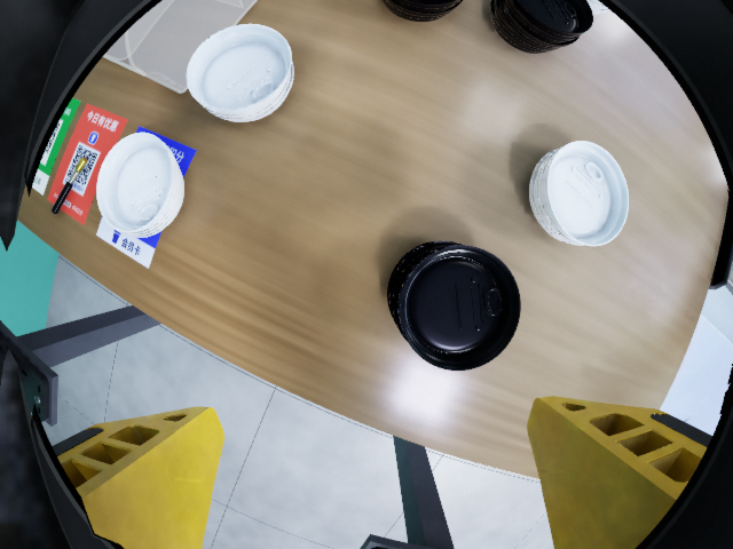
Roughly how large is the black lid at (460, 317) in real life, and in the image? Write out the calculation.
Physical span ≈ 8.4 cm
Endpoints: (460, 246), (460, 370)
Span in the image = 370 − 246 = 124 px
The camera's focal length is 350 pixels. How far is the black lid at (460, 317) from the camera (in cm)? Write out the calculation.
Depth = focal length × physical span / span in the image = 350 × 8.4 / 124 = 23.7 cm
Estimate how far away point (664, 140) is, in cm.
27.4
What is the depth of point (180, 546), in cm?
6.2
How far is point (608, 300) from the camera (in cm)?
28.7
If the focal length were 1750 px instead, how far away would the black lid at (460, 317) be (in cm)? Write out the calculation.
Depth = focal length × physical span / span in the image = 1750 × 8.4 / 124 = 118.5 cm
